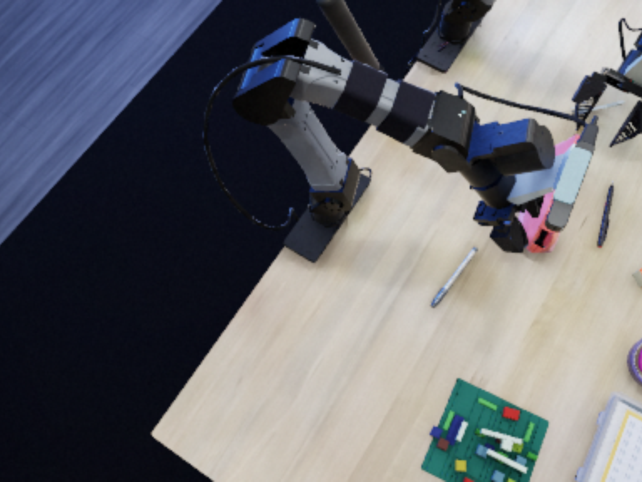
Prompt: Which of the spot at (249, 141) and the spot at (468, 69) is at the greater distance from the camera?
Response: The spot at (249, 141)

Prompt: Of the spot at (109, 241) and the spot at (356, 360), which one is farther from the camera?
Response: The spot at (109, 241)

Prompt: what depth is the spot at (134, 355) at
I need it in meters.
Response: 1.92 m

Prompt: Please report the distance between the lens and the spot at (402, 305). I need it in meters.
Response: 1.04 m

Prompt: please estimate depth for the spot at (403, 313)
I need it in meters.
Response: 1.03 m

